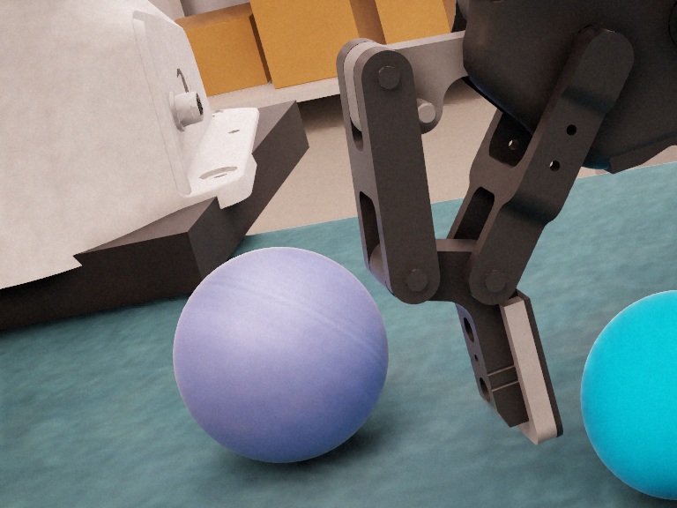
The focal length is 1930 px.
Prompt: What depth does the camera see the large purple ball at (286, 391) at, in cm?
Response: Approximately 54.1 centimetres.

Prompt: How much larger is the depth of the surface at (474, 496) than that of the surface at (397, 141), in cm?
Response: Estimated 8.3 centimetres.

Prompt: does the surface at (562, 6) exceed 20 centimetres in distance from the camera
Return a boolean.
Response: true

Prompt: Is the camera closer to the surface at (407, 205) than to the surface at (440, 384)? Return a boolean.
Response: true

